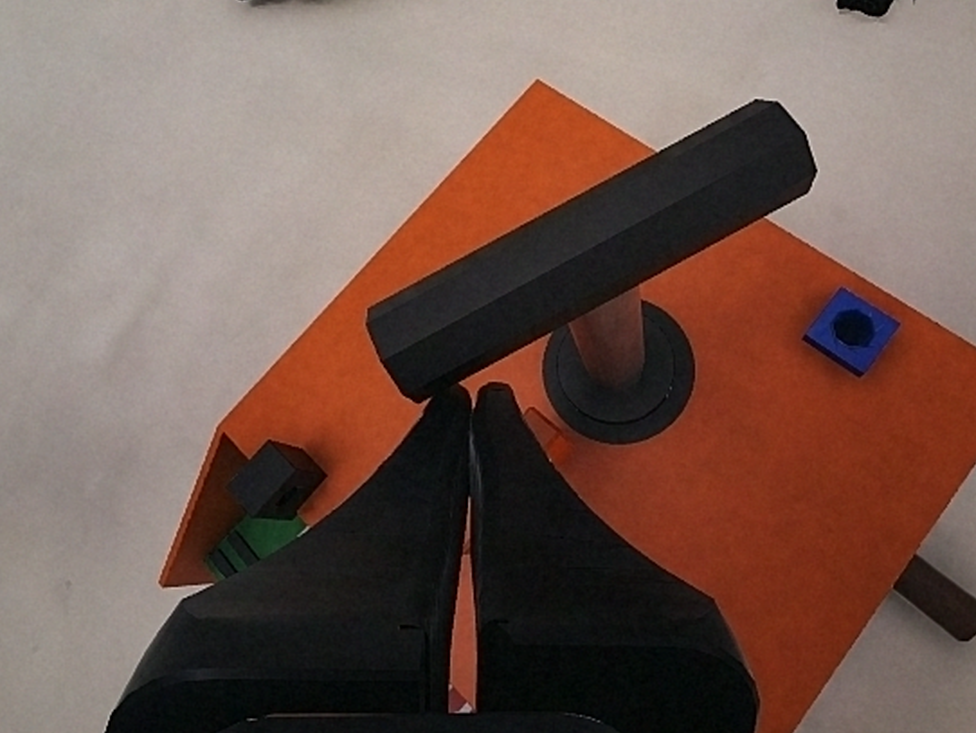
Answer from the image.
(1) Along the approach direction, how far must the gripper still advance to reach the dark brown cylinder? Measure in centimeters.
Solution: about 6.0cm
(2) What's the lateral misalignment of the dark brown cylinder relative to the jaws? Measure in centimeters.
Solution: right: 14.7cm
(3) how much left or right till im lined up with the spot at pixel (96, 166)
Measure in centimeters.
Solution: left: 22.4cm
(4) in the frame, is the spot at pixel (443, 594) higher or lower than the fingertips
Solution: lower
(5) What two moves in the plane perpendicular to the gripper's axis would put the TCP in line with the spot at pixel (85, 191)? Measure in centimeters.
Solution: left: 22.7cm, down: 2.7cm
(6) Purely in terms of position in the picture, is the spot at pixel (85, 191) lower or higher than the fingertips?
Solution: higher
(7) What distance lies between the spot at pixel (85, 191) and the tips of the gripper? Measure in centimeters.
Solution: about 36.5cm
